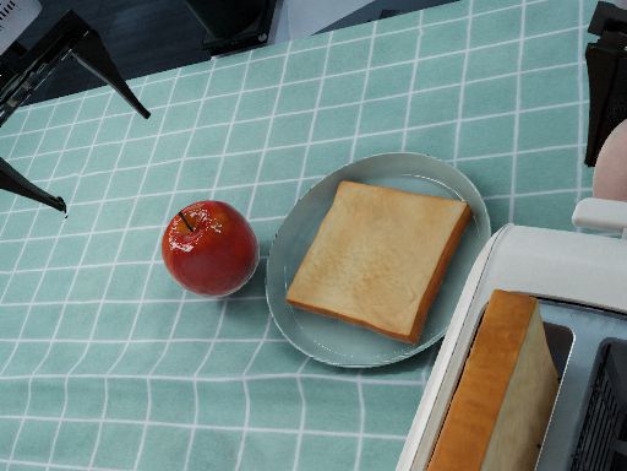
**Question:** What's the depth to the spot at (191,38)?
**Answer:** 86.0 inches

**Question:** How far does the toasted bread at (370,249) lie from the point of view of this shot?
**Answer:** 21.2 inches

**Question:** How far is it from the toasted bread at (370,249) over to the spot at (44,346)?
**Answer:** 13.5 inches

